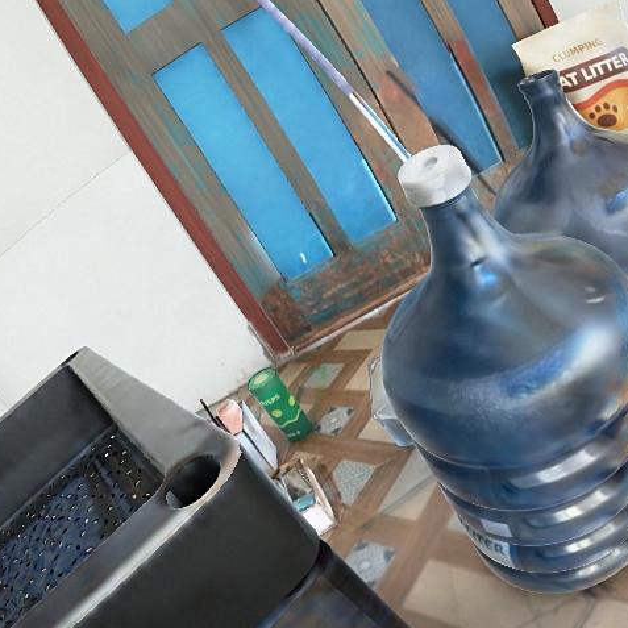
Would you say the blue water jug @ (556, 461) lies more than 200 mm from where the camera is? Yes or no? Yes.
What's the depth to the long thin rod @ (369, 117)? 962 mm.
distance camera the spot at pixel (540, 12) 1050 mm.
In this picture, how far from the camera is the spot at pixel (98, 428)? 417 mm.
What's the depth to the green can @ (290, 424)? 1015 mm.
